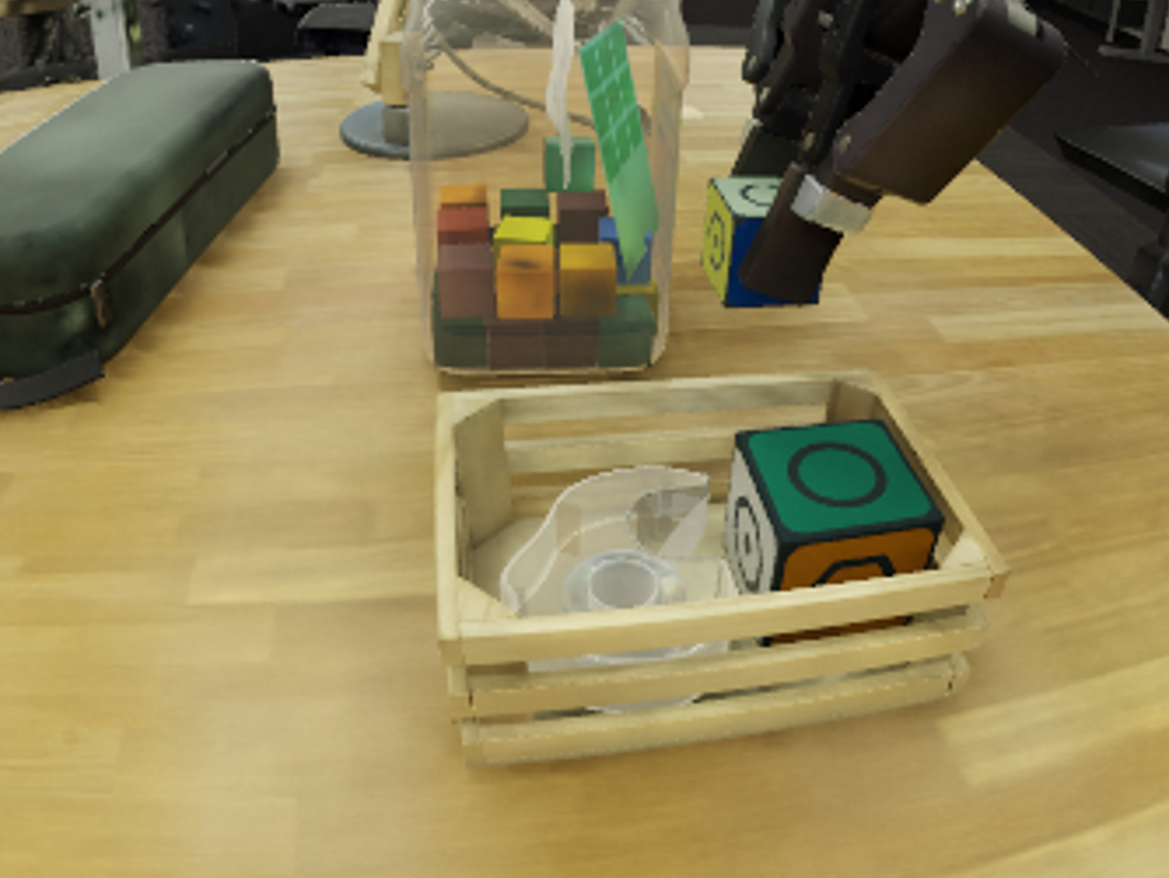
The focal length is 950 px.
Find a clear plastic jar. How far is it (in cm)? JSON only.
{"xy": [519, 260], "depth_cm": 39.3}
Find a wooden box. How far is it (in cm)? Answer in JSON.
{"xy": [530, 704], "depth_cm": 24.3}
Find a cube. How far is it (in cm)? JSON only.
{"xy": [722, 264], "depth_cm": 27.0}
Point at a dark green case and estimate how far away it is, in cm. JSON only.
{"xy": [113, 208], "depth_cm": 39.9}
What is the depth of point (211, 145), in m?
0.503
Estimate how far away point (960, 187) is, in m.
0.670
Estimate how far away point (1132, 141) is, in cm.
81.2
